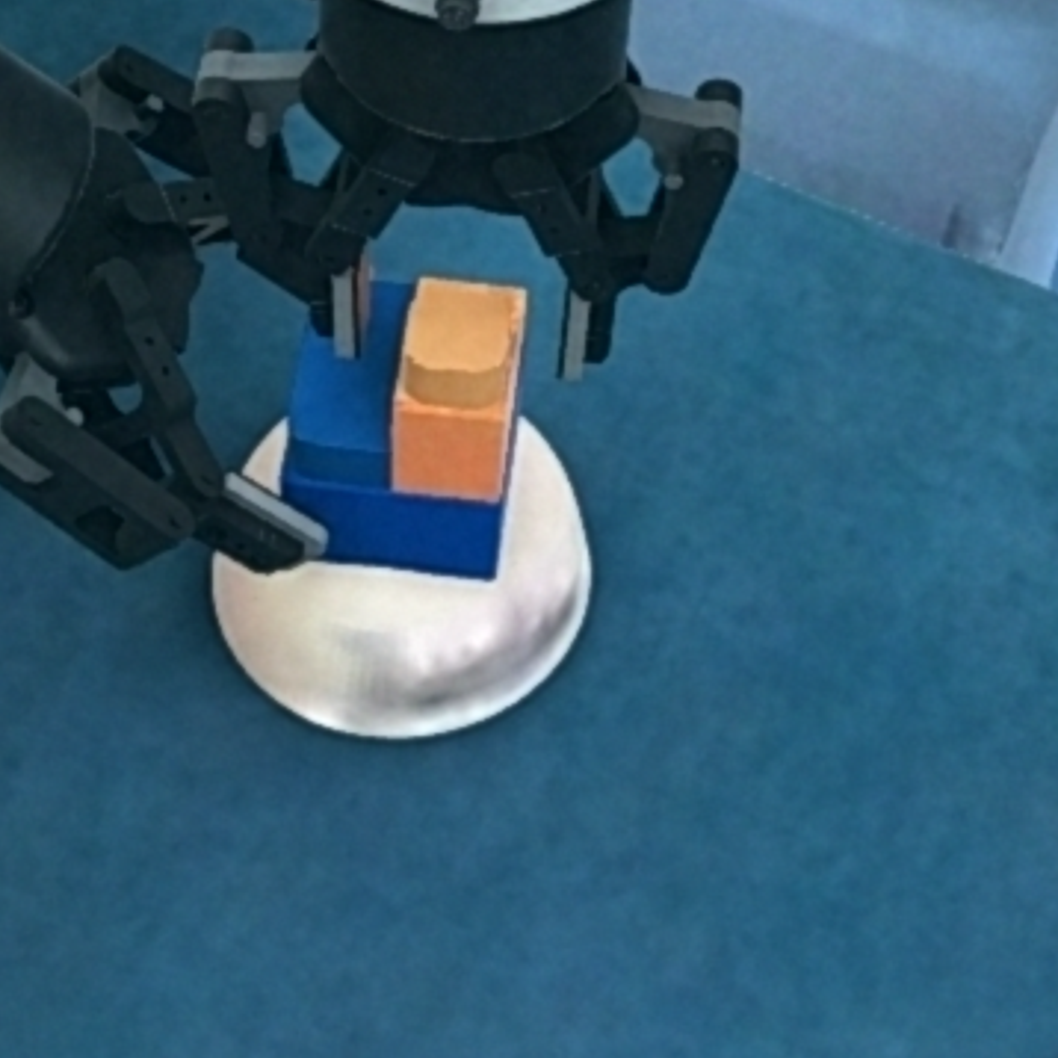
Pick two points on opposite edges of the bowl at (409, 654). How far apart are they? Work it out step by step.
True size ≈ 10.8 cm
Edge pixels: (254, 679), (583, 532)
Size in the image = √((583 − 254)² + (679 − 532)²) = 360 px
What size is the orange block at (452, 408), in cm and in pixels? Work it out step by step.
True size ≈ 6.3 cm
Edge pixels: (440, 496), (470, 283)
Size in the image = √((470 − 440)² + (496 − 283)²) = 215 px
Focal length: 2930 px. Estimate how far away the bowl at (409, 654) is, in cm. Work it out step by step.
Depth = focal length × true size ÷ size in the image = 2930 × 10.8 ÷ 360 = 87.9 cm
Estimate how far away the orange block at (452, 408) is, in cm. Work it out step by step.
Depth = focal length × true size ÷ size in the image = 2930 × 6.3 ÷ 215 = 85.9 cm
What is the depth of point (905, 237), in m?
1.02
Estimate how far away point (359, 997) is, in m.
0.83
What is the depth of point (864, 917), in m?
0.86
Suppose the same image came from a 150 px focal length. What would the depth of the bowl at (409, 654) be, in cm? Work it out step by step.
Depth = focal length × true size ÷ size in the image = 150 × 10.8 ÷ 360 = 4.5 cm
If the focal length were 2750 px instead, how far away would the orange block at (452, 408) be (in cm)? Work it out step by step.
Depth = focal length × true size ÷ size in the image = 2750 × 6.3 ÷ 215 = 80.6 cm
